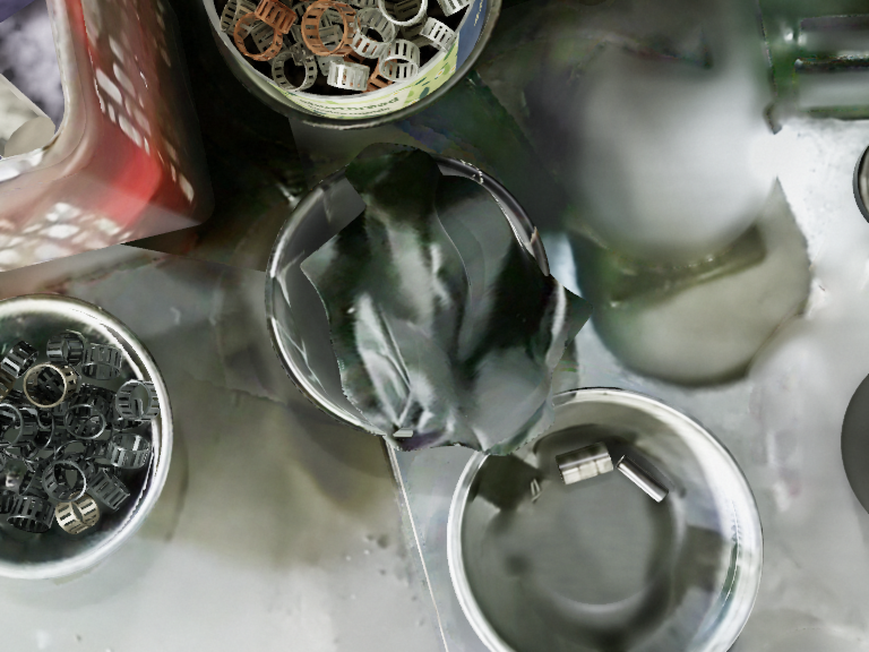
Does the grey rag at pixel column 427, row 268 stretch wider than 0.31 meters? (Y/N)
N
